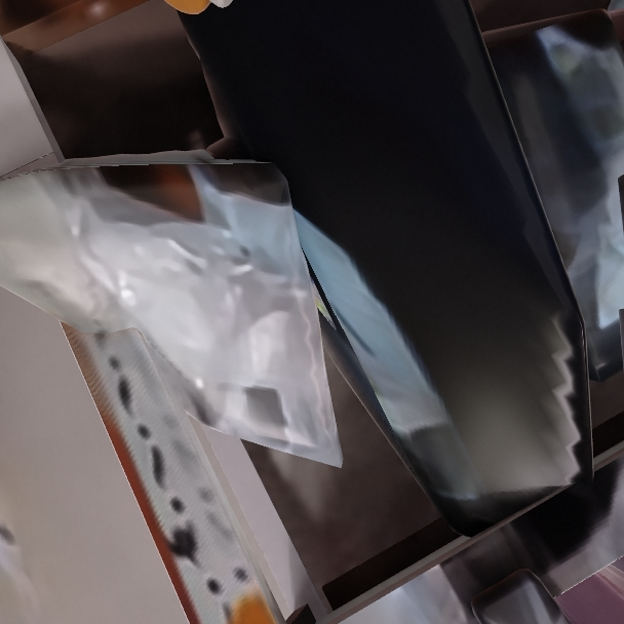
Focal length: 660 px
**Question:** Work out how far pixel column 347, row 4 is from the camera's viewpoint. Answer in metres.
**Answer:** 0.405 m

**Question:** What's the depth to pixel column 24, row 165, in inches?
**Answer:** 19.0 in

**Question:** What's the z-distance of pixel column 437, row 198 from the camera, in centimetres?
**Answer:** 38.9 cm

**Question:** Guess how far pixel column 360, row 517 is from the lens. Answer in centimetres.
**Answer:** 89.9 cm

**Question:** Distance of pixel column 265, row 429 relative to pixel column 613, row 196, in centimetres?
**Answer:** 29.9 cm

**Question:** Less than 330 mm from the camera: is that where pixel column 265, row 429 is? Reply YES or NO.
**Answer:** NO

